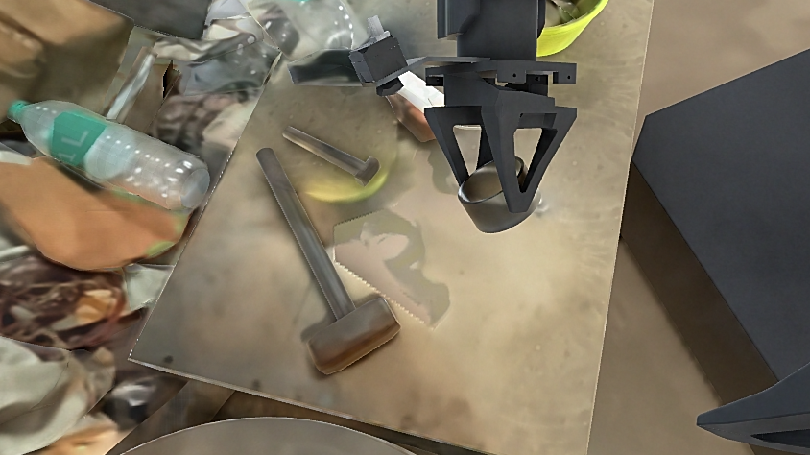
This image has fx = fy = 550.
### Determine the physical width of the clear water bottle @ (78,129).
~7.7 cm

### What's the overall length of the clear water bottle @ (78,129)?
~27.3 cm

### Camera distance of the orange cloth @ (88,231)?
~69.1 cm

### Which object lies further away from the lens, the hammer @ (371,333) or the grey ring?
the hammer

